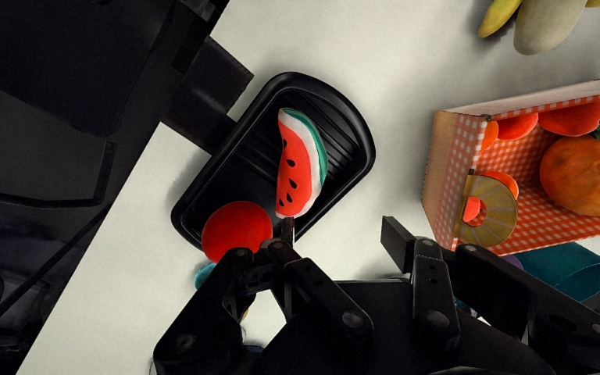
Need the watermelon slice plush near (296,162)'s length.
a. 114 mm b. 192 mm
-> a
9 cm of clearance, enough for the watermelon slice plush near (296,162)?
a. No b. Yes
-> b
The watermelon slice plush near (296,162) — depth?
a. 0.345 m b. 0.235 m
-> b
